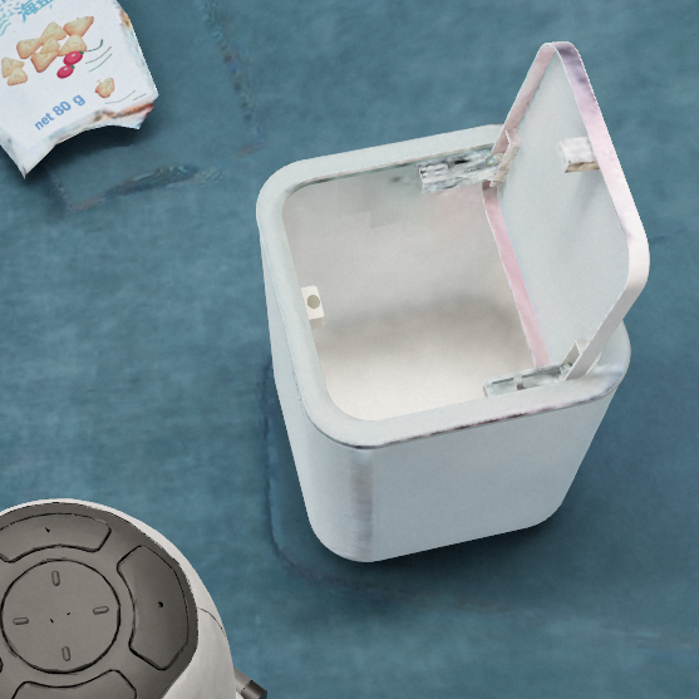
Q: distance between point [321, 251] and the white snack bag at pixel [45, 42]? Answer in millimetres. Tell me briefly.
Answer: Just about 227 mm.
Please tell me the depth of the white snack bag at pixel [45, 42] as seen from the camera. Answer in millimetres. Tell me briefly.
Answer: Roughly 972 mm.
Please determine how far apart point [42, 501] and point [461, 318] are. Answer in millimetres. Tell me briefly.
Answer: Straight line: 466 mm.
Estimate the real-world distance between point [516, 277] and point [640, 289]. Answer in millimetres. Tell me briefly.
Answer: Roughly 117 mm.
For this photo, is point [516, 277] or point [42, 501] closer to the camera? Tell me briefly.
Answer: Pretty sure it's point [42, 501].
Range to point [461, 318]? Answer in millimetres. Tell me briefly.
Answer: It's about 935 mm away.
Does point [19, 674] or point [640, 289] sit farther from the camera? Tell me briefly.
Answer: Looks like point [640, 289].
